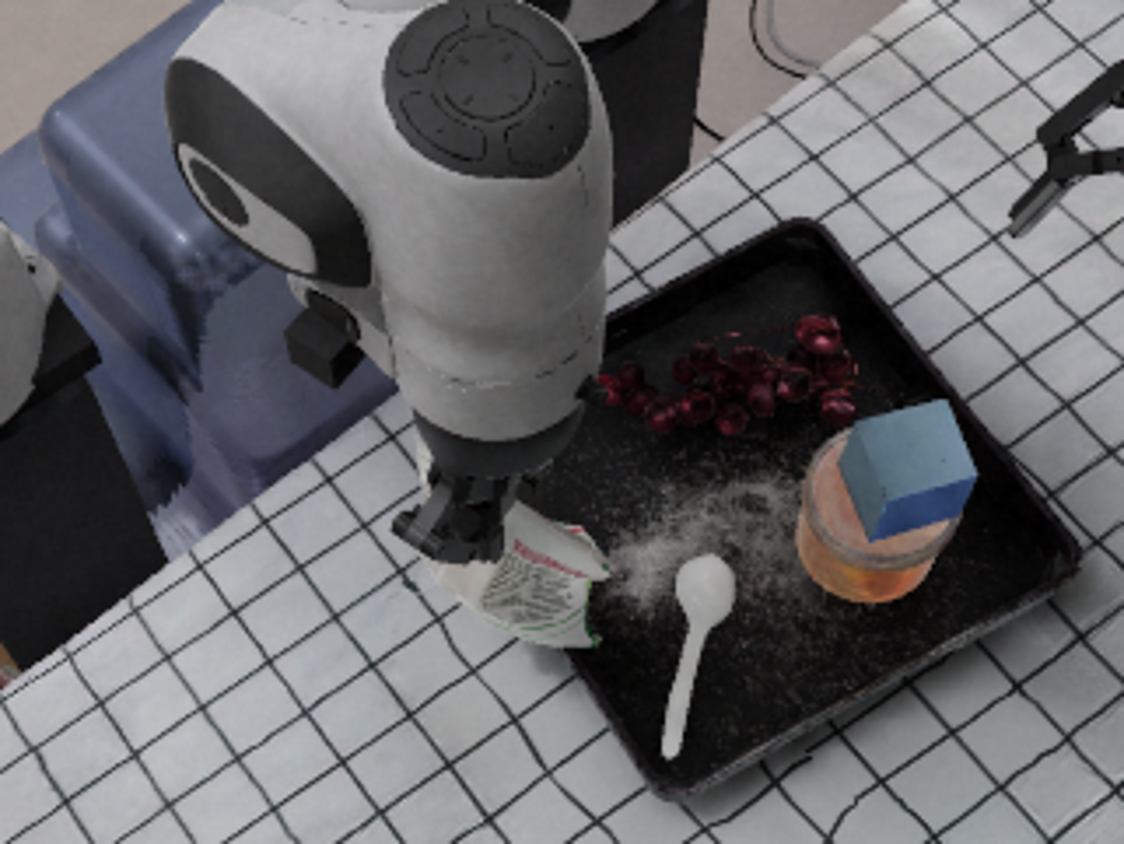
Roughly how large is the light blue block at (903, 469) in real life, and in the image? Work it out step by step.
Real size ≈ 6.6 cm
Opposite edges: (847, 486), (966, 451)
Size in the image = √((966 − 847)² + (486 − 451)²) = 124 px
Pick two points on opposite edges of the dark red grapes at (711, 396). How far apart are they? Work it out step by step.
Real size ≈ 13.6 cm
Opposite edges: (631, 415), (857, 363)
Size in the image = √((857 − 631)² + (415 − 363)²) = 232 px
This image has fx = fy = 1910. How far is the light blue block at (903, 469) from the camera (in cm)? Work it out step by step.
Depth = focal length × real size / size in the image = 1910 × 6.6 / 124 = 101.7 cm
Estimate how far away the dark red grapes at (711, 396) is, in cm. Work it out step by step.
Depth = focal length × real size / size in the image = 1910 × 13.6 / 232 = 112.0 cm
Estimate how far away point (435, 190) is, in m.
0.634
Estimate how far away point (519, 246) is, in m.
0.651
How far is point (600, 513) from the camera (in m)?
1.142
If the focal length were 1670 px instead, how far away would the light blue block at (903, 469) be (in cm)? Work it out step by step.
Depth = focal length × real size / size in the image = 1670 × 6.6 / 124 = 88.9 cm
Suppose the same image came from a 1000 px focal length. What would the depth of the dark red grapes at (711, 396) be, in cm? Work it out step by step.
Depth = focal length × real size / size in the image = 1000 × 13.6 / 232 = 58.6 cm
